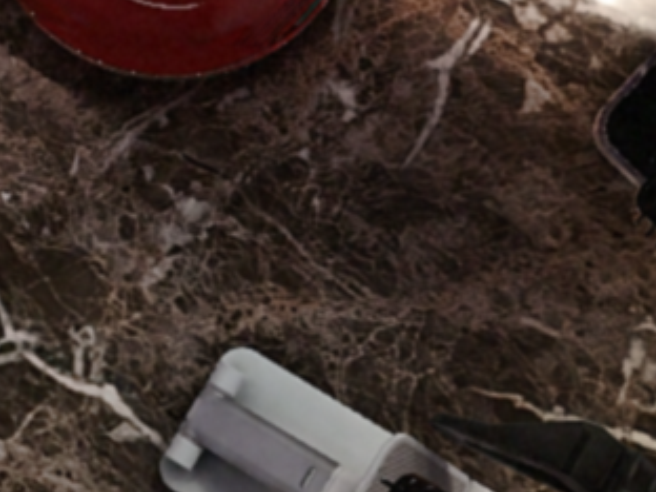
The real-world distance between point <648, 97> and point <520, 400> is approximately 137 millimetres.
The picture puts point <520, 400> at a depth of 725 millimetres.
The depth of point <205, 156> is 723 millimetres.
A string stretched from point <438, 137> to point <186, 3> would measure 120 millimetres.
